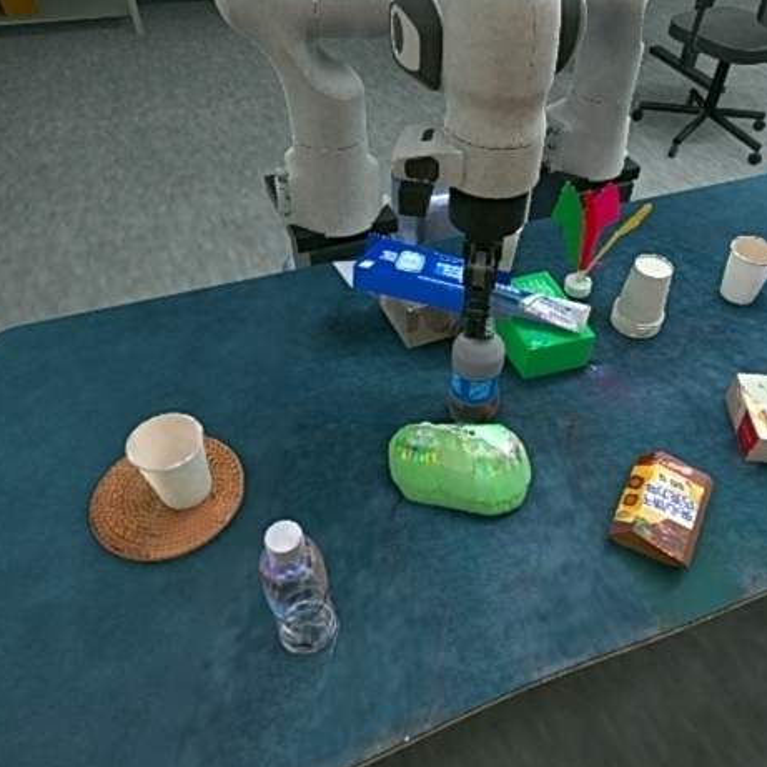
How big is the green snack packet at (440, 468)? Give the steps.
Physical span ≈ 15.7 cm
Opposite edges: (390, 468), (530, 468)
Apparent span = 530 - 390 = 140 px
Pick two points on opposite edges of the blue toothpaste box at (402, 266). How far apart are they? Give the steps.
Physical span ≈ 7.6 cm
Opposite edges: (395, 297), (408, 244)
Apparent span = √((408 - 395)² + (297 - 244)²) = 55 px
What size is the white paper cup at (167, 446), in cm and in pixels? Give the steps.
Physical span ≈ 10.1 cm
Opposite edges: (146, 421), (207, 494)
Apparent span = √((207 - 146)² + (494 - 421)²) = 95 px
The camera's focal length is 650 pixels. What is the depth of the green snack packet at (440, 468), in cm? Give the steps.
Depth = focal length · physical span / apparent span = 650 · 15.7 / 140 = 72.9 cm
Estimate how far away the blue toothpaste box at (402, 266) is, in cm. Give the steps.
Depth = focal length · physical span / apparent span = 650 · 7.6 / 55 = 89.8 cm
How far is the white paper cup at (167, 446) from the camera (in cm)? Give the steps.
Depth = focal length · physical span / apparent span = 650 · 10.1 / 95 = 69.1 cm
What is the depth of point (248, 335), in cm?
89.6
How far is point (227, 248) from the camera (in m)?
2.231
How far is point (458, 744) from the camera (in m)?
1.220
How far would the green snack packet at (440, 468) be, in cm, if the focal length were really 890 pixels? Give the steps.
Depth = focal length · physical span / apparent span = 890 · 15.7 / 140 = 99.8 cm
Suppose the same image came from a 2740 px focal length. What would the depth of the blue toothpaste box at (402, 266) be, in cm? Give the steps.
Depth = focal length · physical span / apparent span = 2740 · 7.6 / 55 = 378.6 cm
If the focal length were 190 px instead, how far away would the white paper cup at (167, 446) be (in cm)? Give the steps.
Depth = focal length · physical span / apparent span = 190 · 10.1 / 95 = 20.2 cm
